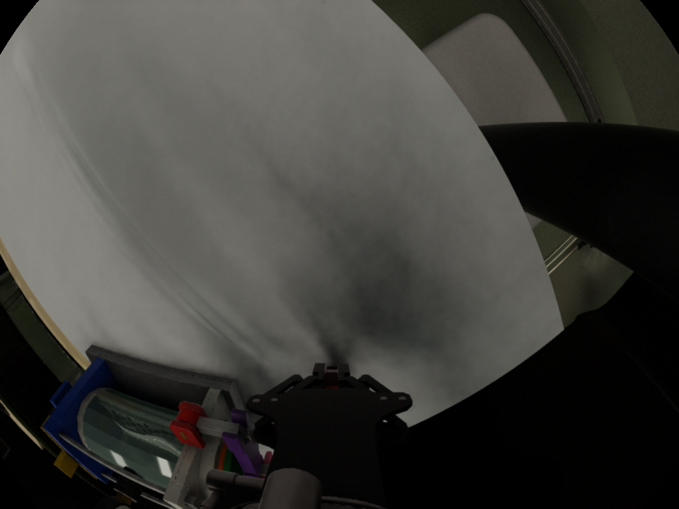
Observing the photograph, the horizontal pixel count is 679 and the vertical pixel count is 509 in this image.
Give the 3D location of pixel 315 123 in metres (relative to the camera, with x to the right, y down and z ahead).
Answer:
(-0.014, -0.076, 0.145)

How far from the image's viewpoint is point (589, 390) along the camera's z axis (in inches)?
26.03

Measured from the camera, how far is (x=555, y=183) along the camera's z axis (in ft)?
0.650

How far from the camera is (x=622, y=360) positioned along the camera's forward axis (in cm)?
61.8

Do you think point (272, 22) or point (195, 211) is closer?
point (272, 22)

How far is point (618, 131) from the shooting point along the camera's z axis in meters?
0.121

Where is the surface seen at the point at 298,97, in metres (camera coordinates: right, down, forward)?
(-0.024, -0.091, 0.139)

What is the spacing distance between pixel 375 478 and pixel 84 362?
0.486m

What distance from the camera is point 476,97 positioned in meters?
0.427

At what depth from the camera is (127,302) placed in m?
0.199

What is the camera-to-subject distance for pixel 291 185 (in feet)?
0.524

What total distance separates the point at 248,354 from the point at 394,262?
144 mm

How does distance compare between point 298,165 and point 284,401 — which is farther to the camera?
point 298,165

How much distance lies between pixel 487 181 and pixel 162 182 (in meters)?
0.220

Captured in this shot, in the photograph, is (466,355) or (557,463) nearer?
(466,355)

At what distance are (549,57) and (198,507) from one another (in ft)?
4.048

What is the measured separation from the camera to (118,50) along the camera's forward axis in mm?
114
